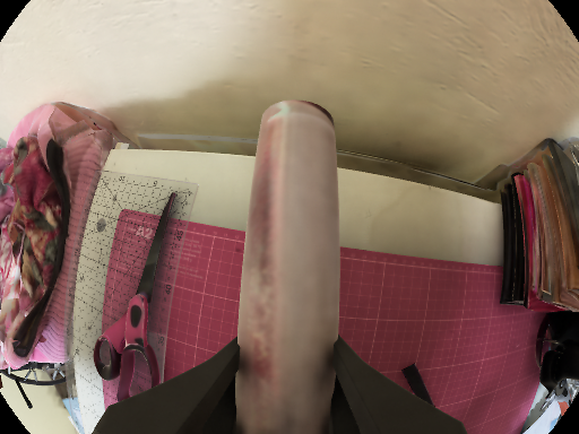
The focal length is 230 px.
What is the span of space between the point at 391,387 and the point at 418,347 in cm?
17.0

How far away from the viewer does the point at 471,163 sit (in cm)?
22.5

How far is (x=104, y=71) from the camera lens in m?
0.16

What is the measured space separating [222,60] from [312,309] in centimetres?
19.3

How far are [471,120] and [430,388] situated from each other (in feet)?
0.87

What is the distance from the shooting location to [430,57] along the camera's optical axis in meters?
0.12

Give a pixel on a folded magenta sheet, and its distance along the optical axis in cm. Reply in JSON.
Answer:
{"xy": [528, 242], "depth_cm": 14.5}

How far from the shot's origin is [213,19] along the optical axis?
0.387 ft

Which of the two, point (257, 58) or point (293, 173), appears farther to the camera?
point (257, 58)

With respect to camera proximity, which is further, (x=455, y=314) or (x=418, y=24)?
(x=455, y=314)

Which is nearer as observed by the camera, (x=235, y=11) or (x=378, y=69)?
(x=235, y=11)

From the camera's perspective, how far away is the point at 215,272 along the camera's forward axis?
0.19 metres

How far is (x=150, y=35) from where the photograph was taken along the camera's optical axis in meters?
0.12

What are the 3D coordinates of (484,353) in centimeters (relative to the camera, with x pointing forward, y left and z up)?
(16.2, -21.7, -15.1)

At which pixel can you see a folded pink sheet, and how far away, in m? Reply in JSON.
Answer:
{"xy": [541, 295], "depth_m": 0.115}

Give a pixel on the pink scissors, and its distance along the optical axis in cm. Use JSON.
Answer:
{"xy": [129, 322], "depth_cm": 15.6}

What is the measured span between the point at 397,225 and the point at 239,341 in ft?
0.57

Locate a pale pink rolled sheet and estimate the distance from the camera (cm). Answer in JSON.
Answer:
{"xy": [275, 306], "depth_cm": 7.8}

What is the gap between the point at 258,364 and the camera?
7.1 centimetres

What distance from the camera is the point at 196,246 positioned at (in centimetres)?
19.1

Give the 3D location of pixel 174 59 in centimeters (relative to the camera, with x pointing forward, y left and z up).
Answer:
(15.5, 10.1, 13.9)
